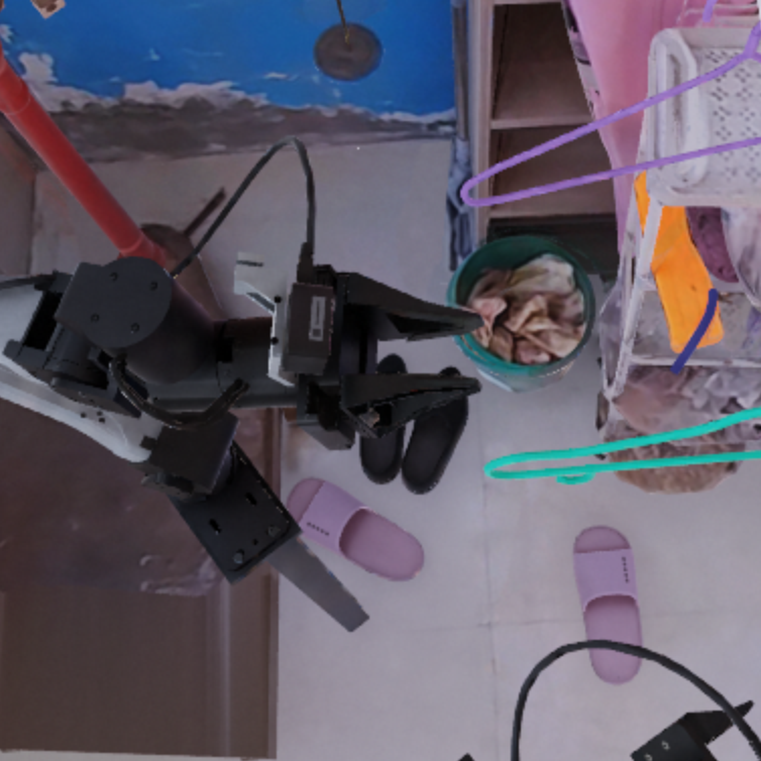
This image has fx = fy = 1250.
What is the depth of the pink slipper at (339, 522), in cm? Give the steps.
Physical span ≈ 27.3 cm
Edges: (288, 493), (421, 569)
Span in the image = √((421 − 288)² + (569 − 493)²) = 153 px
Depth = focal length × physical span / span in the image = 1250 × 27.3 / 153 = 223.0 cm
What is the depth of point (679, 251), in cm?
153.7
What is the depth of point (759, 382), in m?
1.87
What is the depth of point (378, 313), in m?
0.76
